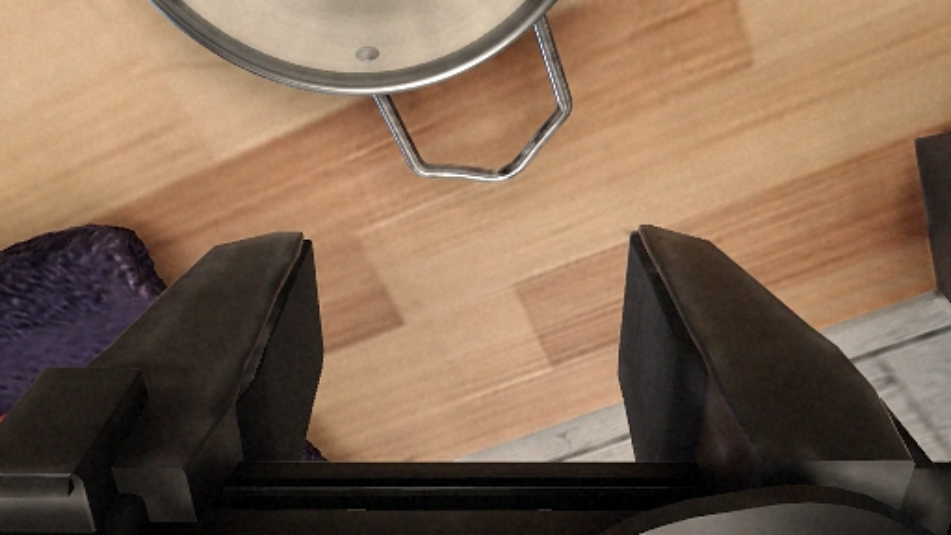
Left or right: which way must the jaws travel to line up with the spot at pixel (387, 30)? left
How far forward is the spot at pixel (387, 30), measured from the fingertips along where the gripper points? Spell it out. seven centimetres
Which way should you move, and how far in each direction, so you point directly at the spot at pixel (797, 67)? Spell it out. right eight centimetres, up one centimetre
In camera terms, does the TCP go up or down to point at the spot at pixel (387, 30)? up
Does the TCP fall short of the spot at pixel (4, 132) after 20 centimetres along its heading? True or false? false
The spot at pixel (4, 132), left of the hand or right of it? left
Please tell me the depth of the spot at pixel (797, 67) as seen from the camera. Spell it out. eighteen centimetres
